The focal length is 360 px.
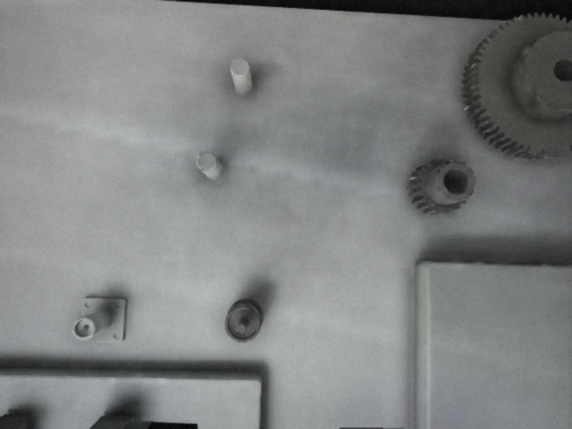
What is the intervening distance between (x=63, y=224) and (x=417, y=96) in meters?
0.163

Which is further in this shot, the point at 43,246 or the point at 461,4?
the point at 461,4

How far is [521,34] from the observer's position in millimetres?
155

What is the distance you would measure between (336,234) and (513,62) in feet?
0.342

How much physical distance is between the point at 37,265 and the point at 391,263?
149 mm

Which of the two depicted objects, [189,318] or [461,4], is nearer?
[189,318]

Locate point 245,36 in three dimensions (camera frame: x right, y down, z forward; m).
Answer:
(-0.018, -0.080, 0.161)

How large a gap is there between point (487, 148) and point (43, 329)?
0.672 feet

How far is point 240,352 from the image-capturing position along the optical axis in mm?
150

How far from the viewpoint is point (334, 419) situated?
149mm

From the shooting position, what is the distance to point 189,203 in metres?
0.154

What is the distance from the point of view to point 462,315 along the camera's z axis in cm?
14.1

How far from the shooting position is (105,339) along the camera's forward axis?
14.7 cm

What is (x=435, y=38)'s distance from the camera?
16.5 centimetres

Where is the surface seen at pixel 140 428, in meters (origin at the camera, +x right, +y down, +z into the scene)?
(-0.030, 0.045, 0.075)

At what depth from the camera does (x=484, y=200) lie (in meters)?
0.160
